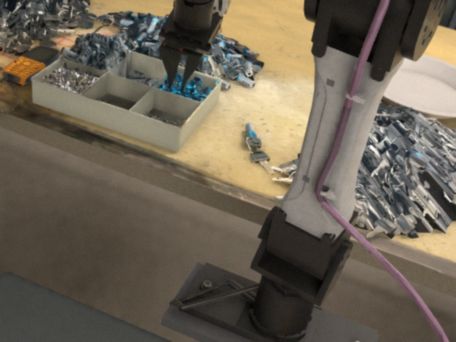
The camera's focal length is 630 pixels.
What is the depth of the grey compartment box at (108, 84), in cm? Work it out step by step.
Real size: about 26.6 cm
Edges: (49, 65), (205, 117)
Apparent size = sqrt((205 - 49)^2 + (117 - 65)^2) = 164 px
Distance from the camera = focal length * real size / apparent size = 630 * 26.6 / 164 = 102.2 cm
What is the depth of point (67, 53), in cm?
102.0
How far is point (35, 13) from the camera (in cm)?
119.3
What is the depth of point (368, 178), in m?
0.914
